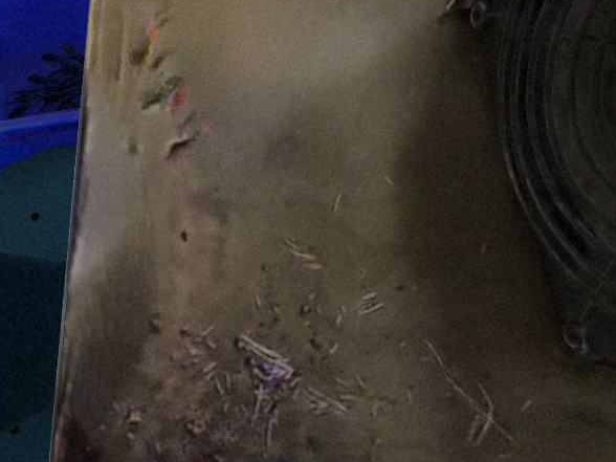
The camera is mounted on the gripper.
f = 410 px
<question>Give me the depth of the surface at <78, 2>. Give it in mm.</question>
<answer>Approx. 814 mm.</answer>
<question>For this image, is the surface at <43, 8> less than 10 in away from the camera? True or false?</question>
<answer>False.</answer>
